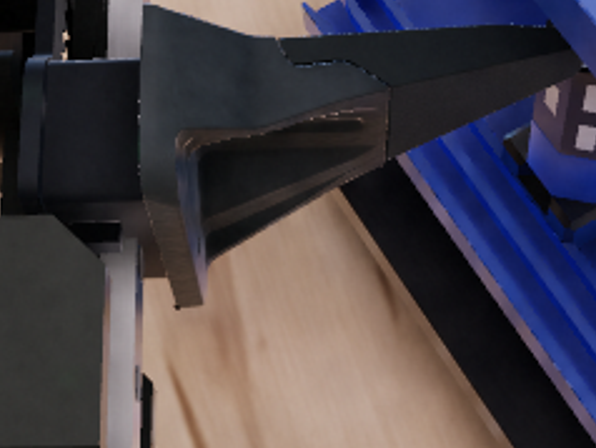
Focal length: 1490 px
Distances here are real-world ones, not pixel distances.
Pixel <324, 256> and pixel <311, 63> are 142 millimetres apart.
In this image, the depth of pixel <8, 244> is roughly 206 millimetres.
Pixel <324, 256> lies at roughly 374 millimetres from the camera.
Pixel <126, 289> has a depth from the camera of 231 millimetres.
